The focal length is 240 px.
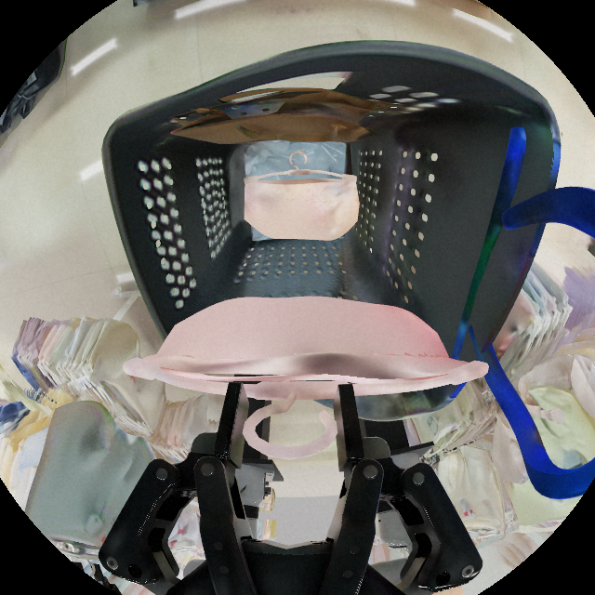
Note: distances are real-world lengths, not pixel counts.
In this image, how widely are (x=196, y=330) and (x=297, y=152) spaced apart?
0.47 m

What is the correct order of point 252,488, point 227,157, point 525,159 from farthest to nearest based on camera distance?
point 227,157 → point 252,488 → point 525,159

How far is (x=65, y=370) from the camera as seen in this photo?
1.063ft

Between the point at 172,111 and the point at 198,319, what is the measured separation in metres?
0.24

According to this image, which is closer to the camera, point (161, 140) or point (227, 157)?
point (161, 140)

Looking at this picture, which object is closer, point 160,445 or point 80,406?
point 80,406

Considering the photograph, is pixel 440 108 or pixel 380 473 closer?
pixel 380 473

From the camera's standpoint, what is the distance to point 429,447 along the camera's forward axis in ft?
1.49

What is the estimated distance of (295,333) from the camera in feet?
0.78

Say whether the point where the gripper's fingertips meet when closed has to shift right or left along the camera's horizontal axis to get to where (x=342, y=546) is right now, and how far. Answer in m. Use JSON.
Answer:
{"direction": "right", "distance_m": 0.017}

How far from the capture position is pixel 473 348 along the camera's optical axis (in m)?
0.22

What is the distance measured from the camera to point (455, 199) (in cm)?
23.3

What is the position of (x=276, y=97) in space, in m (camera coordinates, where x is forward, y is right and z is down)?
(0.201, -0.023, -0.224)

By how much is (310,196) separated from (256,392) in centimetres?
51.0

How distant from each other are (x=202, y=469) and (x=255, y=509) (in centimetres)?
56.0

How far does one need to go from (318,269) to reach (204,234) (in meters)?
0.28

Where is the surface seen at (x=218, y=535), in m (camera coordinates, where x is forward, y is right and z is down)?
(0.045, -0.024, 0.074)

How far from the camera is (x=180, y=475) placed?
6.7 cm

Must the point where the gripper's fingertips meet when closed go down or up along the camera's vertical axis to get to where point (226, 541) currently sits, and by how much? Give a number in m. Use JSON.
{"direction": "down", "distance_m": 0.028}

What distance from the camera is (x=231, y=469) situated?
7.8 cm

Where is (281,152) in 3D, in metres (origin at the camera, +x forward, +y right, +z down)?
(0.512, -0.040, -0.353)

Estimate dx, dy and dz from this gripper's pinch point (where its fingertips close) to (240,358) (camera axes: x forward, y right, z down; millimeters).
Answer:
(86, -46, 6)

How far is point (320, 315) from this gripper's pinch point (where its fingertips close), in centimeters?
16.9

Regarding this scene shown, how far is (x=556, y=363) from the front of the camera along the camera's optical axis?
200 mm

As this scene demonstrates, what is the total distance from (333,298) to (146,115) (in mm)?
321

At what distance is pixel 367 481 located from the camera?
0.07 metres

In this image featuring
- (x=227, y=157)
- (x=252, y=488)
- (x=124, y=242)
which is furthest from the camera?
(x=227, y=157)
